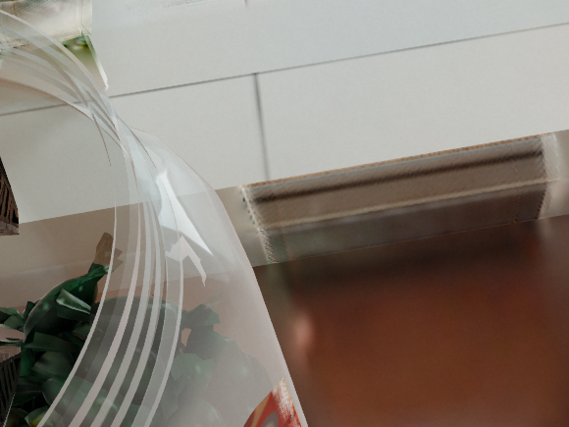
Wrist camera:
Guess how far the green candy @ 81,311 is from the lens. In centimeters, please. Reply in plain English.
=> About 24.0 centimetres from the camera.
Is it the case that the spot at pixel 28,355 is closer to the camera than the spot at pixel 534,287?
=> yes
Please compute the straight-line distance between the spot at pixel 404,370 and the green candy @ 81,311. In centimeters, please. Reply in plain English.
=> approx 12.9 centimetres
What's the distance to the spot at pixel 380,341 from the camera position? In centimeters, please. Reply in plain English.
=> 32.3 centimetres.
what depth is the spot at pixel 541,392 at
In centimeters, please. Reply in plain English.
=> It's 30.6 centimetres away.
Compute the depth of the spot at pixel 469,319 in camera coordinates. In centimeters, please. Reply in plain English.
=> Around 32.3 centimetres.
What's the camera depth reading for the spot at pixel 318,343? In centimeters, please. Reply in plain English.
=> 32.6 centimetres or so.
